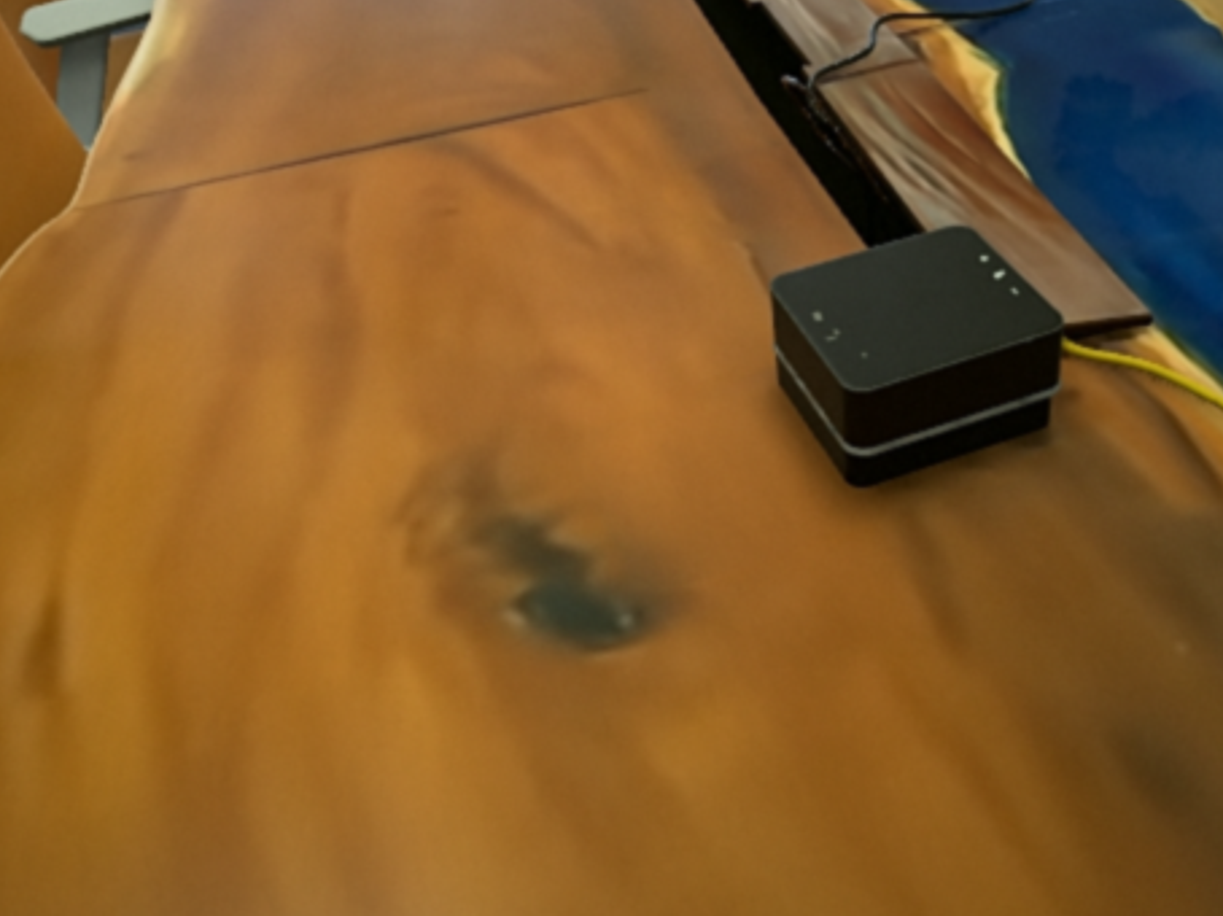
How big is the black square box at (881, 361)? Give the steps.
Real size: about 15.6 cm
Endpoints: (786, 393), (1053, 304)
Apparent size = sqrt((1053 - 786)^2 + (393 - 304)^2) = 281 px
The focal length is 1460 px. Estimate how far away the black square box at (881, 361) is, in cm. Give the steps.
Distance = focal length * real size / apparent size = 1460 * 15.6 / 281 = 81.1 cm
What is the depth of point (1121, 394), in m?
0.827
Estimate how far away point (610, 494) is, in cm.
81.1
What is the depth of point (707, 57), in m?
1.232
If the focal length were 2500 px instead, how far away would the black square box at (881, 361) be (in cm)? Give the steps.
Distance = focal length * real size / apparent size = 2500 * 15.6 / 281 = 138.8 cm
